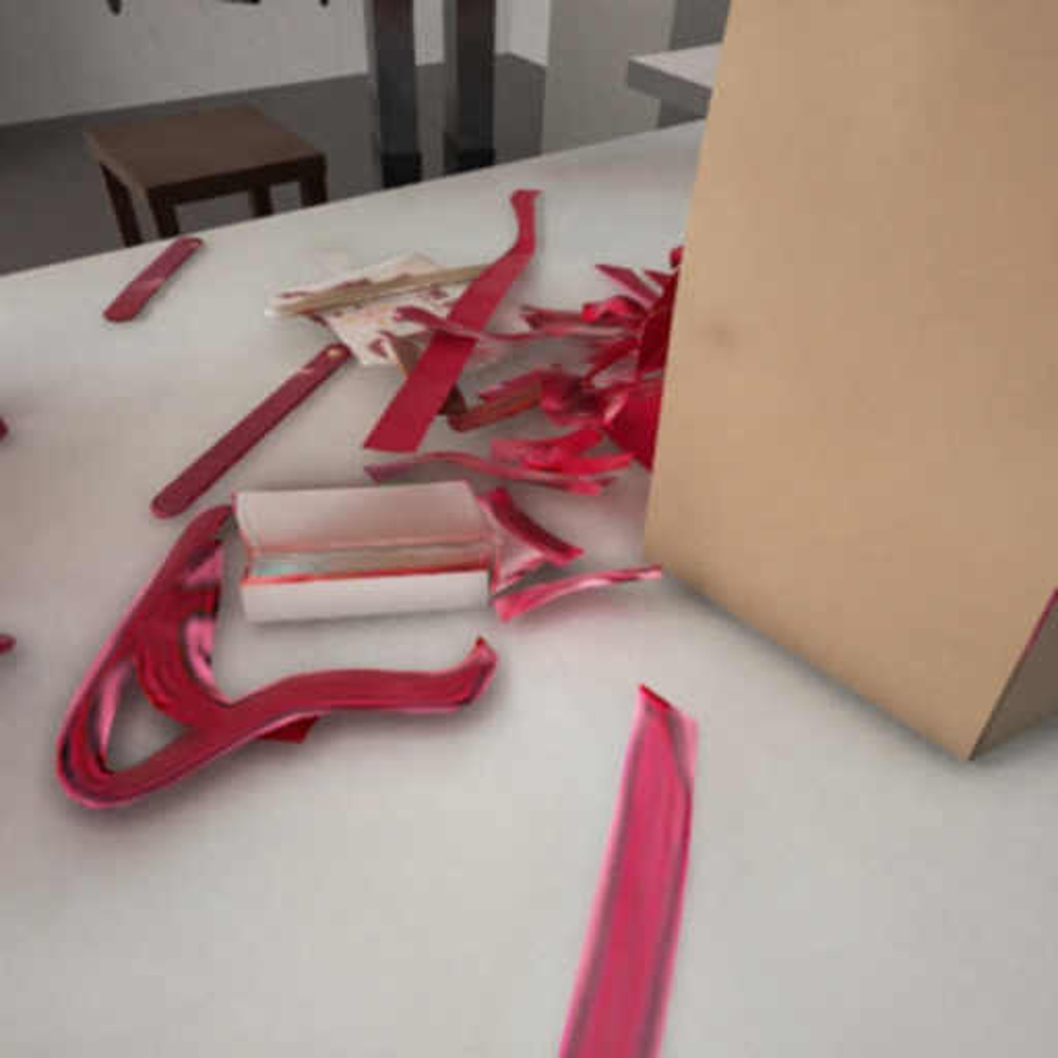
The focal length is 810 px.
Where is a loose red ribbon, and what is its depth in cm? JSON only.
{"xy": [643, 901], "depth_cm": 21.0}
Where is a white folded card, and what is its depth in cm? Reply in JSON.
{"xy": [346, 527], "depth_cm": 28.3}
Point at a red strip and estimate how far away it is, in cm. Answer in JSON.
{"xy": [399, 416], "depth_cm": 31.3}
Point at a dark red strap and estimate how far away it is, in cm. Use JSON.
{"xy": [279, 401], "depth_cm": 35.6}
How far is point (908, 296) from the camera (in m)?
0.20
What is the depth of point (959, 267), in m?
0.19
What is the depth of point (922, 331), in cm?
19.7
